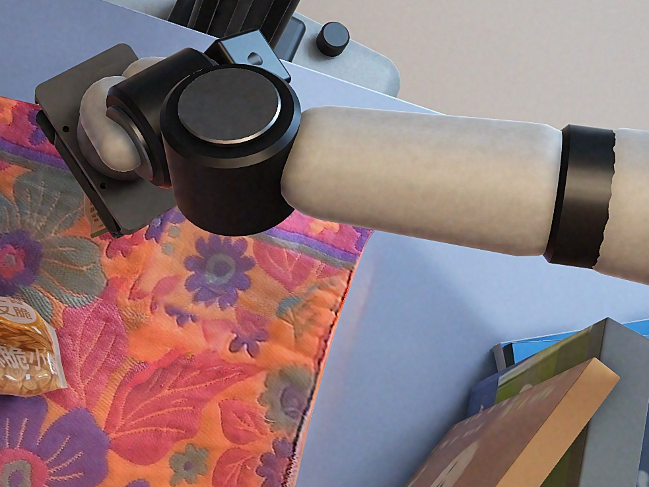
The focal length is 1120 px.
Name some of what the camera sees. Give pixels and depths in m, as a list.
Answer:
- round cracker bag (11, 353): 0.742 m

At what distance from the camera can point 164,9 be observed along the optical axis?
146.2 cm

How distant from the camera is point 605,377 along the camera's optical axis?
0.614 meters

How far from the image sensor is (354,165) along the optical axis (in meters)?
0.495

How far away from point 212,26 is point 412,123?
2.690 ft

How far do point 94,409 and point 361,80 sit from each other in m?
0.833

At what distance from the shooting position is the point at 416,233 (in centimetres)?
50.9

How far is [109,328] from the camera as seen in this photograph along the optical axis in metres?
0.792

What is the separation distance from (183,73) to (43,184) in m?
0.289

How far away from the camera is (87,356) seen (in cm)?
78.3

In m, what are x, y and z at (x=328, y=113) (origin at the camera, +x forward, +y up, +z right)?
(0.507, 0.059, 0.002)

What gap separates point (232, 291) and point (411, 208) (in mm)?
348

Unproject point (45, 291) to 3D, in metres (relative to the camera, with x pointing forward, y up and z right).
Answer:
(0.789, -0.033, -0.195)

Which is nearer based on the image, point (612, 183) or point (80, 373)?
point (612, 183)

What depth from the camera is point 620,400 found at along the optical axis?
62.9 cm

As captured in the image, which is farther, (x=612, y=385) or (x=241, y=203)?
(x=612, y=385)

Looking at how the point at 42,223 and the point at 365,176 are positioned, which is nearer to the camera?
the point at 365,176

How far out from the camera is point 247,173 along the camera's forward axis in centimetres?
49.5
